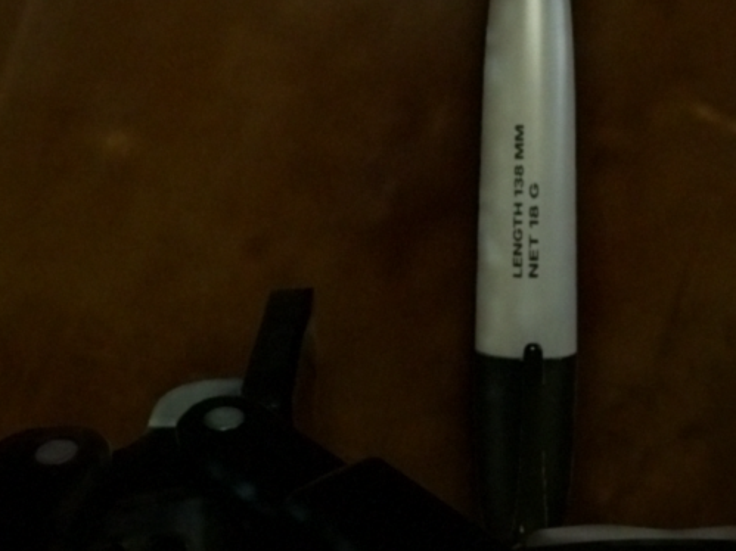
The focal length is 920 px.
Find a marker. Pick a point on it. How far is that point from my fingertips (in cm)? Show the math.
Where the fingertips would meet: at (553, 309), depth ~ 17.0 cm
Marker: at (527, 128), depth ~ 19.0 cm
Ahead = object depth - fingertip depth = 19.0 - 17.0 = 2.0 cm
Right of the fingertips ~ -0.2 cm
Down from the fingertips ~ -3.6 cm
Total distance = sqrt(ahead**2 + right**2 + down**2) = sqrt(2.0**2 + (-0.2)**2 + (-3.6)**2) = 4.1 cm
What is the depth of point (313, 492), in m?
0.09
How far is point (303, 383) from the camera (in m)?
0.13
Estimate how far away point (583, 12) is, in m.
0.20
